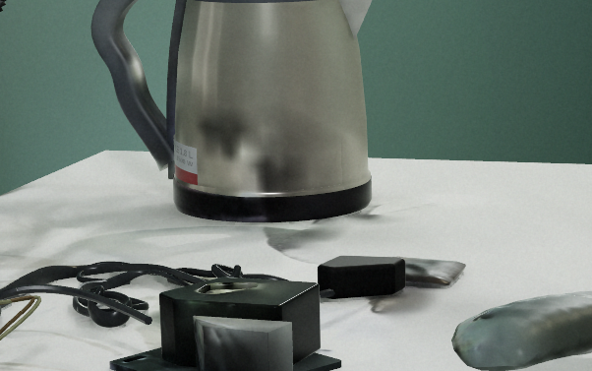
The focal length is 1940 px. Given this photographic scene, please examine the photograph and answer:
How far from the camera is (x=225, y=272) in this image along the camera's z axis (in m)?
1.340

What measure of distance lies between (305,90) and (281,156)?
5.7 cm

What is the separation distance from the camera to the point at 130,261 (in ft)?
4.740

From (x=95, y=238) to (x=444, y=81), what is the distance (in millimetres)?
1286

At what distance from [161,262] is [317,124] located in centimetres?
20.3

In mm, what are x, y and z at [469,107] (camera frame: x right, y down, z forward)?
(250, -112, 2811)

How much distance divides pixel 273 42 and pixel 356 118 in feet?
0.334

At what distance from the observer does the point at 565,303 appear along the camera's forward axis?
1.026 meters

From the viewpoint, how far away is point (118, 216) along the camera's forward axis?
5.286 ft

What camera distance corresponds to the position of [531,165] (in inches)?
71.19

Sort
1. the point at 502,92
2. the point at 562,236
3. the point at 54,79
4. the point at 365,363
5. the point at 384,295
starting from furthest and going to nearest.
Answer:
the point at 502,92
the point at 54,79
the point at 562,236
the point at 384,295
the point at 365,363

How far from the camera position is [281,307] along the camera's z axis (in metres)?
1.126

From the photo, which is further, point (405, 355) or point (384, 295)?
point (384, 295)

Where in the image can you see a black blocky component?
(280, 326)

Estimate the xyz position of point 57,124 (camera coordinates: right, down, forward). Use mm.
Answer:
(-255, -65, 2077)

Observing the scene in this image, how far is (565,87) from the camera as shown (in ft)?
10.035

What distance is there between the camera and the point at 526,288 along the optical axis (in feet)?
4.401

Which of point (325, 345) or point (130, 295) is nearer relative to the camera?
point (325, 345)

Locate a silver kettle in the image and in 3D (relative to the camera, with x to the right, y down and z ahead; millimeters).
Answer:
(270, 106), at (-20, -63, 1557)
